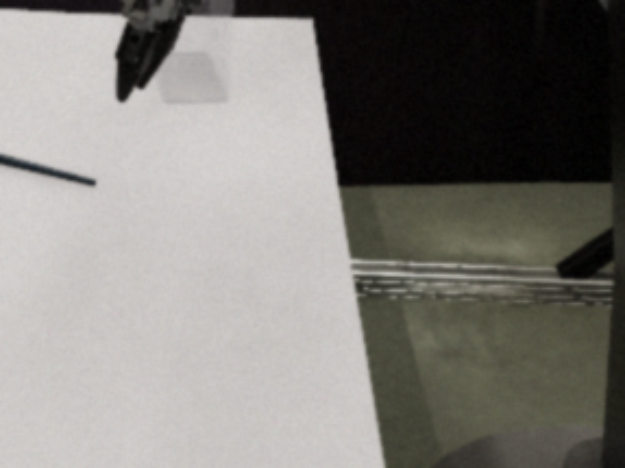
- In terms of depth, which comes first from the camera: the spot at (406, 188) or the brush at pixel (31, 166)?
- The brush at pixel (31, 166) is closer.
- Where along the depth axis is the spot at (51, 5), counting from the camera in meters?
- Close to 2.2 m.
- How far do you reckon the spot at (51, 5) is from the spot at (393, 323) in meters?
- It comes to 0.9 m.
